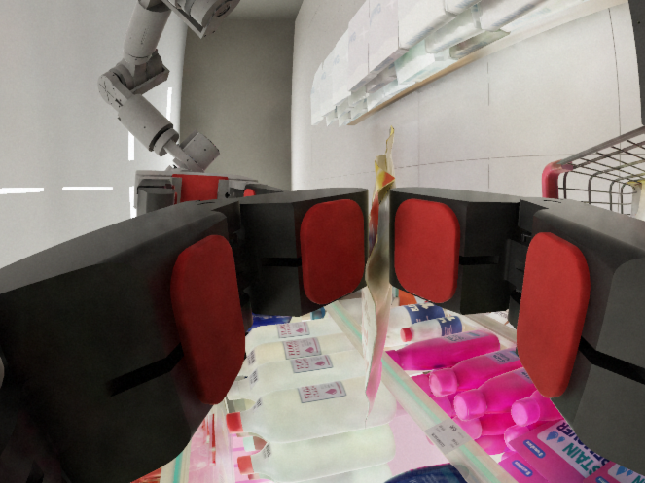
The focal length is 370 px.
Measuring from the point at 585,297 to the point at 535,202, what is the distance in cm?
4.8

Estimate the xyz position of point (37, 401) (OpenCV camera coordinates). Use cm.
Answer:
(-4.7, 2.3, 4.2)

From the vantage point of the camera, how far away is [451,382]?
0.569 metres

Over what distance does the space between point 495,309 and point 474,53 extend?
1978 millimetres

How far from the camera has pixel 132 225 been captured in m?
0.081

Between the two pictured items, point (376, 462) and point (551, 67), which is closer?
point (376, 462)

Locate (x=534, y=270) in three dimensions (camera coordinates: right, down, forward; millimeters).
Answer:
(47, 6, 72)

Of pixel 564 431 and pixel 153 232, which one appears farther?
pixel 564 431

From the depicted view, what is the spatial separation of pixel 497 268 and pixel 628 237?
59 millimetres

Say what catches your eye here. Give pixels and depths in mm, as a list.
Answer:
- shopping cart (548,184): 510 mm
- white bottle (282,410): 484 mm

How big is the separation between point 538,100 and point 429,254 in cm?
163.4

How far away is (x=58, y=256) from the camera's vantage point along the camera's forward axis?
5.8 cm

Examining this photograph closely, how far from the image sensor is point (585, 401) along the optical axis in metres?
0.050

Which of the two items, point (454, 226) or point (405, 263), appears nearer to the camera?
point (454, 226)

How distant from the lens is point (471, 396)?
494mm

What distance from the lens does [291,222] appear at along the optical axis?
11.3cm

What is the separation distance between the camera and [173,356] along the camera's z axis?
6.5 centimetres

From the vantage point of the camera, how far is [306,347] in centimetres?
68.1
